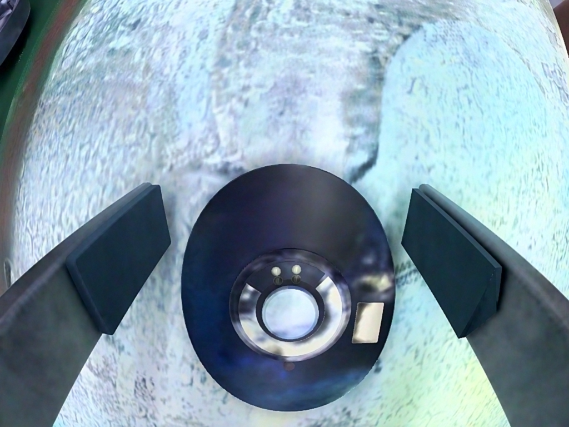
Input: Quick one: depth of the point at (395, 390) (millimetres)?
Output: 95 mm
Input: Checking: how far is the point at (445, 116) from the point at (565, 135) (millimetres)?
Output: 104 mm
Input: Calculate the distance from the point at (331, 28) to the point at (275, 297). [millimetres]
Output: 109 mm
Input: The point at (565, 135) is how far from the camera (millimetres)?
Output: 92 mm
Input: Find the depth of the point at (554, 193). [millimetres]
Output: 93 mm
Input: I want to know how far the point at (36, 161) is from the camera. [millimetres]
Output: 97 mm
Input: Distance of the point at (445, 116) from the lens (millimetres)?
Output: 94 mm
